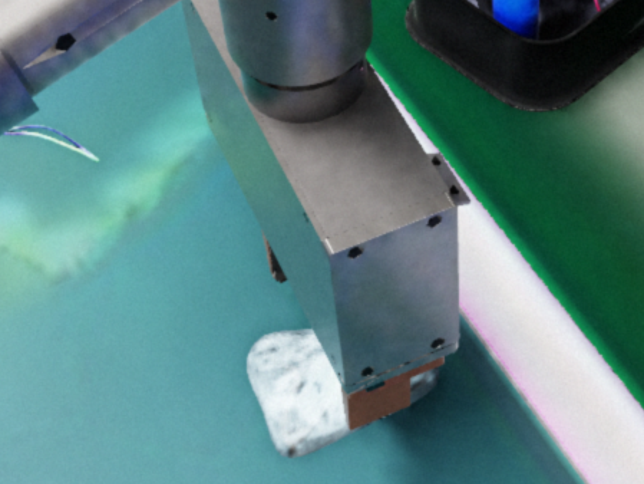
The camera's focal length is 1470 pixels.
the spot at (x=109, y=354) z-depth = 66.3 centimeters
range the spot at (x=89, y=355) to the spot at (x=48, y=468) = 5.7 centimeters
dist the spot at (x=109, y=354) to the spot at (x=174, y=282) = 4.6 centimeters
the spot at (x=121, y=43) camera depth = 78.2 centimeters
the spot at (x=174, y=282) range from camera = 68.5 centimeters
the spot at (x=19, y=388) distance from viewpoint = 65.6 centimeters
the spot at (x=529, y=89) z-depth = 72.7 centimeters
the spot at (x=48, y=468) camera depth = 63.0 centimeters
